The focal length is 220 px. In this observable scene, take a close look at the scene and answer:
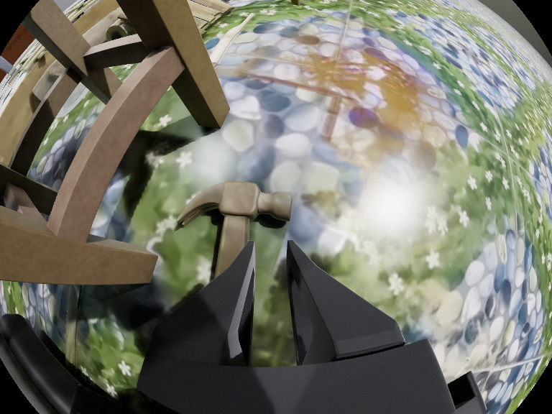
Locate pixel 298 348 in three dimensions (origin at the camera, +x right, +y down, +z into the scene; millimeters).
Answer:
(10, 63, 82)

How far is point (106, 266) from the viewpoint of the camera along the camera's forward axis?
0.460ft

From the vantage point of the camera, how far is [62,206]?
93 mm

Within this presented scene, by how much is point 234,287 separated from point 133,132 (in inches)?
5.70

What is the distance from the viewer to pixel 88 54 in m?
0.15

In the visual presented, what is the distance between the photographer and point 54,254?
0.282 ft

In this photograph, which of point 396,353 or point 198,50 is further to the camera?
point 198,50

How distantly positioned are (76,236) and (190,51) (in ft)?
0.58

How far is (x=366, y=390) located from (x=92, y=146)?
0.577 feet

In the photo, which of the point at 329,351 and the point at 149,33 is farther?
the point at 149,33

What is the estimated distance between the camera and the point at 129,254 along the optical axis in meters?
0.17

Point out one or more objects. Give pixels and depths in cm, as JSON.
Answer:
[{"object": "brown wooden low stool", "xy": [182, 44], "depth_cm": 13.5}, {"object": "thin pale strip", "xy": [231, 34], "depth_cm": 32.7}]

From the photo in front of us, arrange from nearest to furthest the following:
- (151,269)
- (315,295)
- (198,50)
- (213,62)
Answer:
(315,295) < (198,50) < (151,269) < (213,62)

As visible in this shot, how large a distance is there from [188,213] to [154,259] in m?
0.07

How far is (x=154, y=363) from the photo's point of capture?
0.108 feet

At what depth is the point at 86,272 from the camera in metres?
0.12

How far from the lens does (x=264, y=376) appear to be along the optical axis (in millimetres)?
34

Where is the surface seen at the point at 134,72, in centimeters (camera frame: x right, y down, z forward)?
(-11.1, -10.6, 12.1)
